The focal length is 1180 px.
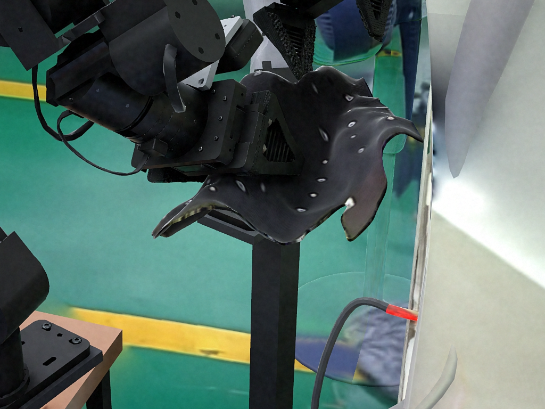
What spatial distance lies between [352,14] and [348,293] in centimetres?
75.6

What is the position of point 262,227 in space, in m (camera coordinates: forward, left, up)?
(0.900, 0.007, -0.017)

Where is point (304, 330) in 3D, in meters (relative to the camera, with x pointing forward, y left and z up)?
(2.352, -0.064, -0.251)

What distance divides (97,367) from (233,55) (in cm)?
69.5

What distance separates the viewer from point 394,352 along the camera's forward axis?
7.520ft

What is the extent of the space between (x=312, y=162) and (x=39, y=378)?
32.6 centimetres

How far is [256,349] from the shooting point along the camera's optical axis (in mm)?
1512

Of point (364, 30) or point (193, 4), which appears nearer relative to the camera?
point (193, 4)

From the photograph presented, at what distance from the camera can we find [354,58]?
1.956 metres

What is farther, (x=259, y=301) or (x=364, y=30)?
(x=364, y=30)

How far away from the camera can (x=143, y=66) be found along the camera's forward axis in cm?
80.2

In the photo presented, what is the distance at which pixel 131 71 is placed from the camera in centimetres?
80.7

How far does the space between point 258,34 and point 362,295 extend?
1.540 metres

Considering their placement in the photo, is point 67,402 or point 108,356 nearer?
point 67,402

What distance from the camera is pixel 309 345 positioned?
2315 millimetres

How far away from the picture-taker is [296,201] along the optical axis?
3.094 feet

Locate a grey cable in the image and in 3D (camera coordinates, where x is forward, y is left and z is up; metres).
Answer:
(317,385), at (1.198, -0.046, -0.184)

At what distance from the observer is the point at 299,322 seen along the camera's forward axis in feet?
7.797
